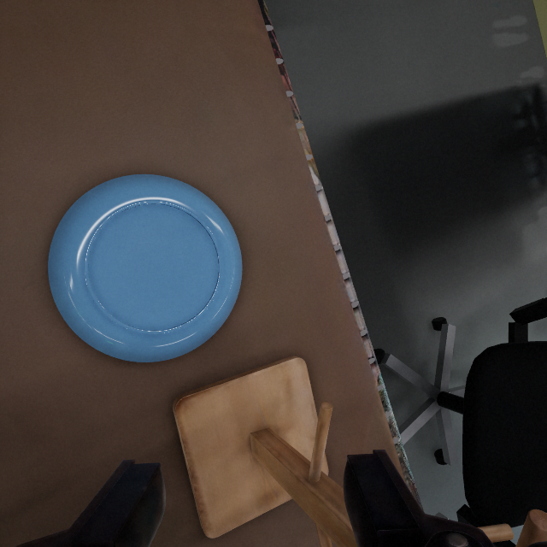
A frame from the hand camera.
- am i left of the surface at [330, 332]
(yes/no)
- yes
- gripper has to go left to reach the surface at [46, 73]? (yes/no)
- yes
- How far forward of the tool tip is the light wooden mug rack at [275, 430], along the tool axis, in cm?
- 30.7 centimeters
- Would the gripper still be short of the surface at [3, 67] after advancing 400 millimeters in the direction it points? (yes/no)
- no
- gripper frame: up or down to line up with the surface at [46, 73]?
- up
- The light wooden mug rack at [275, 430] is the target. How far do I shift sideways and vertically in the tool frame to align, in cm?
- right: 0.7 centimeters and down: 10.2 centimeters
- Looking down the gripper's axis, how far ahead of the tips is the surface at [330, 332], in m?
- 0.353 meters
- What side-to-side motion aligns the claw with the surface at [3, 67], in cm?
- left: 24.6 centimeters
